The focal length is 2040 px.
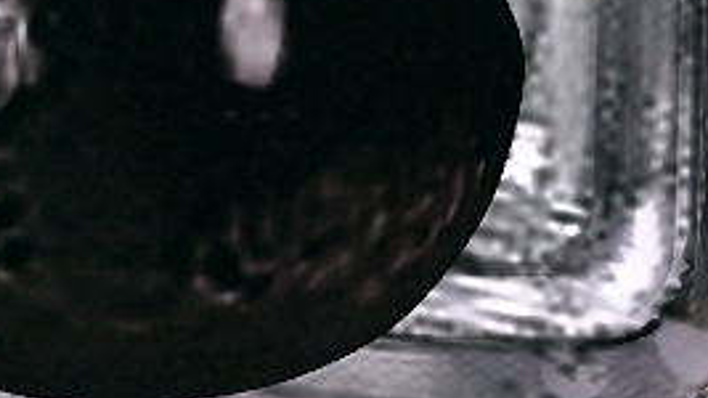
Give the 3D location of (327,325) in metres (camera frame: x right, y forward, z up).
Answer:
(-0.003, 0.214, -0.013)

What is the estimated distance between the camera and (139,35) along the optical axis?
196mm

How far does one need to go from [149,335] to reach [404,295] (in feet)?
0.102

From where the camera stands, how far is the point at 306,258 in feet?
0.669

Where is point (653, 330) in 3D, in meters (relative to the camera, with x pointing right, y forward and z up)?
(0.039, 0.270, -0.017)

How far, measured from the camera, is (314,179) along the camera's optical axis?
0.201 meters

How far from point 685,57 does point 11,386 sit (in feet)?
0.337

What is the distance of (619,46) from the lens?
10.57 inches

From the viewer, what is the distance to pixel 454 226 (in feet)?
0.722

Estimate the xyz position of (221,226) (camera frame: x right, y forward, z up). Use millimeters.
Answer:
(-13, 197, -3)

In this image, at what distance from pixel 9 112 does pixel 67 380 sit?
3.1 cm

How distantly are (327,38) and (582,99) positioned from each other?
72 millimetres

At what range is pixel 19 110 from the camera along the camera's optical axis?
19.6 centimetres

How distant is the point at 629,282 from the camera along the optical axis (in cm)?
27.0

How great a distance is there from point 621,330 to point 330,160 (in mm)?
80

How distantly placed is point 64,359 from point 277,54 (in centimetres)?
3.8

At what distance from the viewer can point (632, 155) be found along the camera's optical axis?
0.270 meters

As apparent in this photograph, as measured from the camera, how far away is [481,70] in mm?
216
